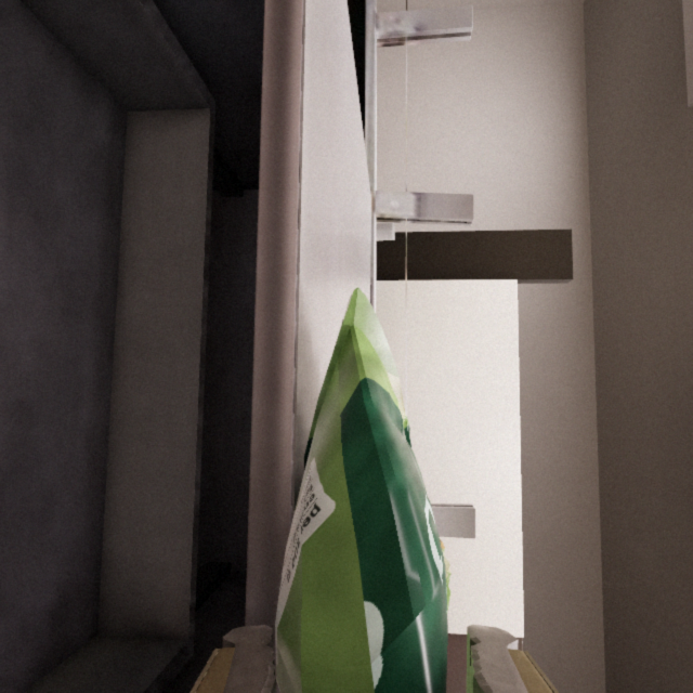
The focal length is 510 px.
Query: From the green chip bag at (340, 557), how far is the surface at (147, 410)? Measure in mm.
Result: 381
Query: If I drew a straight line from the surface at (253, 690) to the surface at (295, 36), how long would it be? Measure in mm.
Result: 249
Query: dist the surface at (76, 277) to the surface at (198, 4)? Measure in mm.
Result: 244
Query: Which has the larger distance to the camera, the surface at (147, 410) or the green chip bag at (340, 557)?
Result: surface at (147, 410)
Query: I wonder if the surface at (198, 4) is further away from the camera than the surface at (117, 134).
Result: nope
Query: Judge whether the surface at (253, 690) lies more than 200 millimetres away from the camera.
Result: nope
